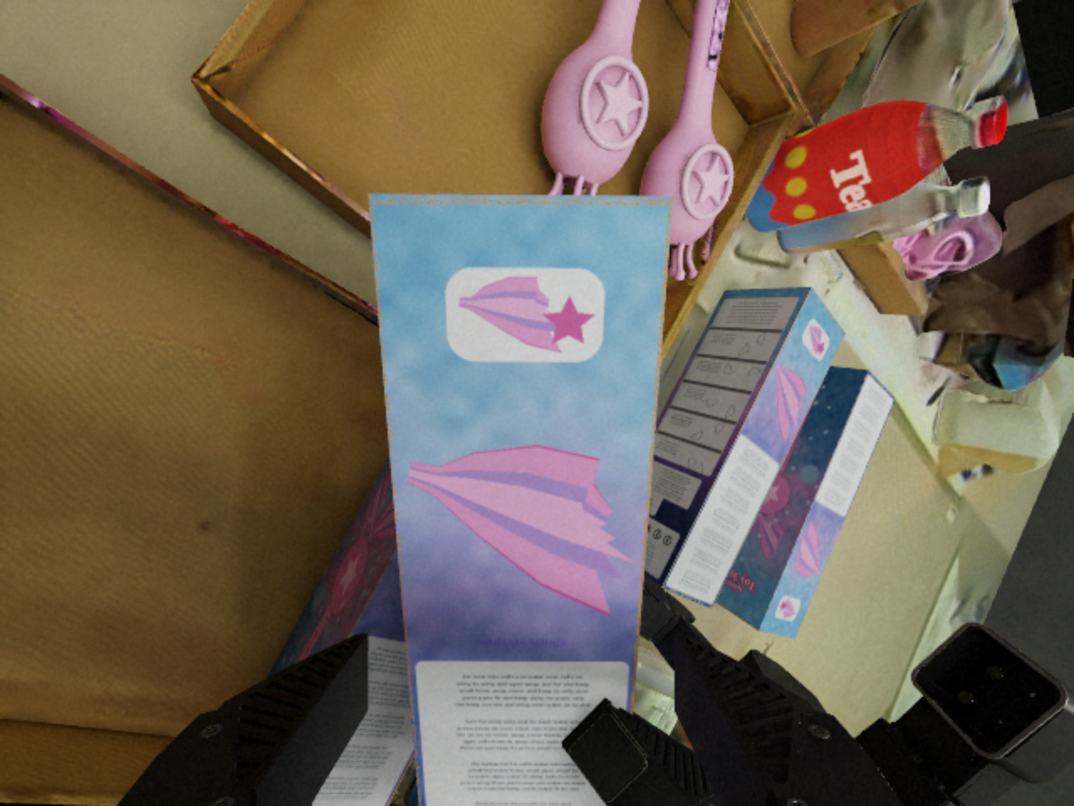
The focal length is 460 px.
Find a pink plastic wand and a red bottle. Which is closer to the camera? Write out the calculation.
Pink plastic wand: pixel (574, 136), depth ~ 34.0 cm
Red bottle: pixel (839, 150), depth ~ 41.7 cm
Depths: 34.0 < 41.7
Closer: pink plastic wand
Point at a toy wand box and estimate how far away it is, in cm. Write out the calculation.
Pixel: (489, 469)
Opposite edges: (392, 499), (649, 501)
Span in the image = sqrt((649 - 392)**2 + (501 - 499)**2) = 257 px
Actual span ~ 8.5 cm
Depth = focal length * actual span / span in the image = 460 * 8.5 / 257 = 15.2 cm
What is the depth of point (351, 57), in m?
0.305
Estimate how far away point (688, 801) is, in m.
0.157
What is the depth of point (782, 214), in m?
0.485
